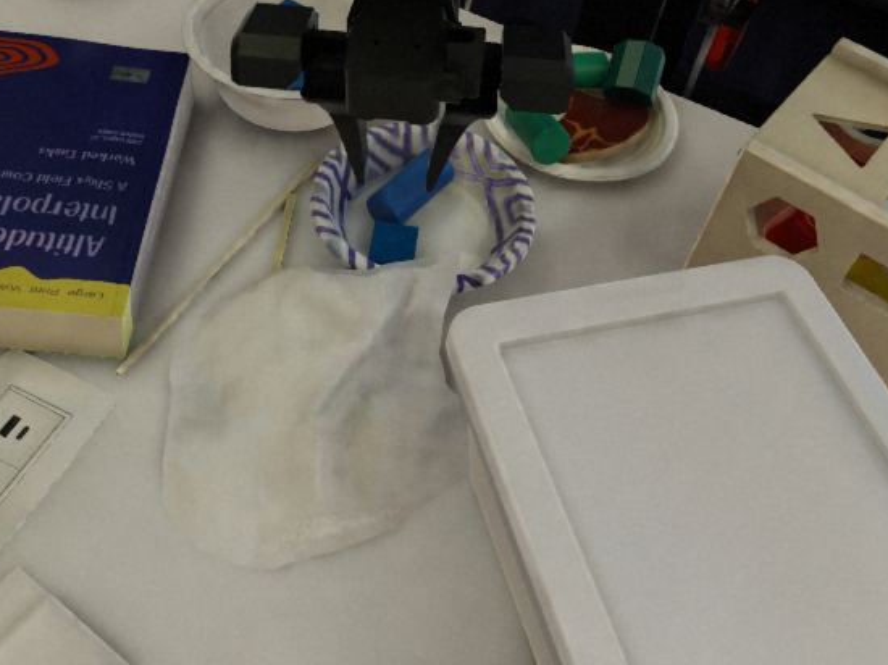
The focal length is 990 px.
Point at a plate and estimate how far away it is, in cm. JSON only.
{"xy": [620, 165], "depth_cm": 71.8}
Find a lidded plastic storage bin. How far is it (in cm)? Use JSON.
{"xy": [520, 586], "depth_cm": 48.6}
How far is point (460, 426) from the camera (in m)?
0.579
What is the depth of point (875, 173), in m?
0.559
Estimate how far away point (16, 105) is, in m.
0.658
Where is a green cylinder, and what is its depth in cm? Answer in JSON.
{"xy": [551, 147], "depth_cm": 69.5}
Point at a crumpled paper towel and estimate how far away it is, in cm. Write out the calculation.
Location: (296, 430)
Edge pixels: (304, 266), (320, 554)
Size in pixels = √((320 − 304)² + (554 − 266)²) = 288 px
Real size ≈ 17.3 cm
Distance = focal length × real size ÷ size in pixels = 990 × 17.3 ÷ 288 = 59.5 cm
